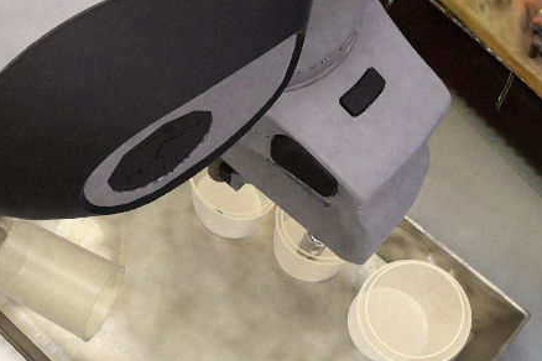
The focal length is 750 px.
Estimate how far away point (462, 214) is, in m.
0.576
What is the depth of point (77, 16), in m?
0.158
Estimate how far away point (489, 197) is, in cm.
58.3
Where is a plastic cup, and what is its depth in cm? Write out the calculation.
Position in the image: (84, 276)
Edge pixels: (38, 314), (73, 242)
Size in pixels = sqrt((73 - 38)^2 + (314 - 242)^2) = 80 px
True size ≈ 5.1 cm
Distance = focal length * true size / size in pixels = 750 * 5.1 / 80 = 47.8 cm
